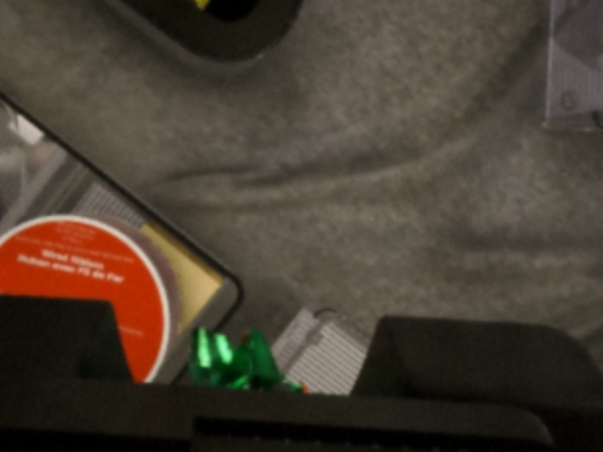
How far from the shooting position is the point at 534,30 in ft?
0.960

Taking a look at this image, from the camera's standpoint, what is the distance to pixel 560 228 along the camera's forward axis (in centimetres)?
30.4

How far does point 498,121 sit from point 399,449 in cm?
28.0

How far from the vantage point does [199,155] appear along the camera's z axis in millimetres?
273

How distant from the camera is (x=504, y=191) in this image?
298mm

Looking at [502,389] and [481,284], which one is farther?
[481,284]

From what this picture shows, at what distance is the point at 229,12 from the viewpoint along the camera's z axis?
0.840 ft

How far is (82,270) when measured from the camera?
0.717ft

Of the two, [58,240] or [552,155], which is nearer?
[58,240]

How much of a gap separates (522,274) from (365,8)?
0.170 metres

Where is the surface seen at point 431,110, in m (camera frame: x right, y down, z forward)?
(0.069, -0.064, 0.289)

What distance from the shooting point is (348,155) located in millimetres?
281

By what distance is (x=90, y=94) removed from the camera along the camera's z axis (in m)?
0.264

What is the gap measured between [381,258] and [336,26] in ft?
0.430

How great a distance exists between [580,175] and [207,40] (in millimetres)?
221

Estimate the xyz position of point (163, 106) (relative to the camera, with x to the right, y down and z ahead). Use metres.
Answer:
(-0.078, -0.067, 0.270)

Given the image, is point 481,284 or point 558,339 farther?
point 481,284
